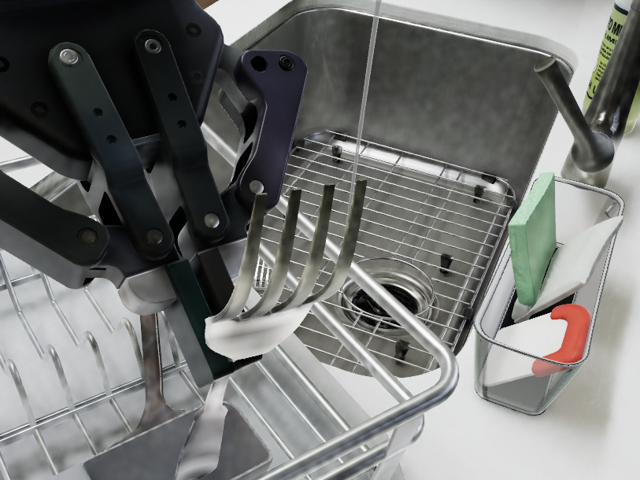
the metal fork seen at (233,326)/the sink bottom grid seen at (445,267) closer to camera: metal fork
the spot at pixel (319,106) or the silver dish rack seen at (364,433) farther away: spot at pixel (319,106)
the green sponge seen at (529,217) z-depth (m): 0.55
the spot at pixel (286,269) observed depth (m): 0.16
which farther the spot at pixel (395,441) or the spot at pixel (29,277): spot at pixel (29,277)
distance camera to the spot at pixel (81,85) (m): 0.22
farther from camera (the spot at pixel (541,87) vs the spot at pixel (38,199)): spot at pixel (541,87)
